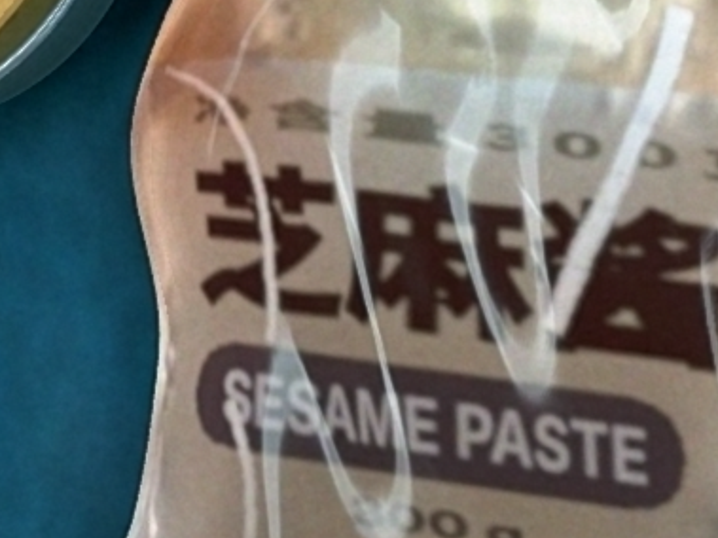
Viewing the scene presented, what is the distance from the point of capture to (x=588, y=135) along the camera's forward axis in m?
0.133

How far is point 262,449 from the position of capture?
0.471 ft

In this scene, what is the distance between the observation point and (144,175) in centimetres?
15.5

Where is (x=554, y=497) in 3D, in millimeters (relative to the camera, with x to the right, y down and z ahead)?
(22, 26, 135)

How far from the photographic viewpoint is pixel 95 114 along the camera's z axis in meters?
0.173

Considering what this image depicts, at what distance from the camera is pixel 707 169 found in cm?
13.2

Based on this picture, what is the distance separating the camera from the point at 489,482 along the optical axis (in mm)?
136

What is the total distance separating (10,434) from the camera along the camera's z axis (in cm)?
17.7

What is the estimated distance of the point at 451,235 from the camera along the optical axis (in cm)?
13.7

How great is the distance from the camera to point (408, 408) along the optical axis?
13.7 cm

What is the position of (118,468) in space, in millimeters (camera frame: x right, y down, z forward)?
(-34, 29, 174)

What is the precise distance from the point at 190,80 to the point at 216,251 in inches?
0.84

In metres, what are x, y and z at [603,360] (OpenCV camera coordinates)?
(0.027, 0.010, 0.132)
